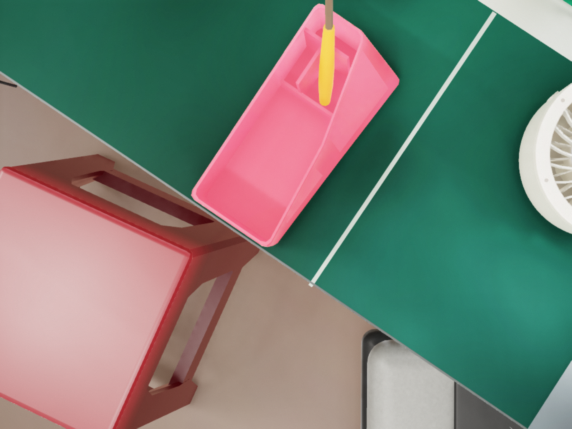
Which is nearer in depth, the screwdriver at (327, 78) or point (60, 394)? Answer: The screwdriver at (327, 78).
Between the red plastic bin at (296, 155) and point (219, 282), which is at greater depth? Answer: Point (219, 282).
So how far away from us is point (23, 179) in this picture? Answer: 99.0 centimeters.
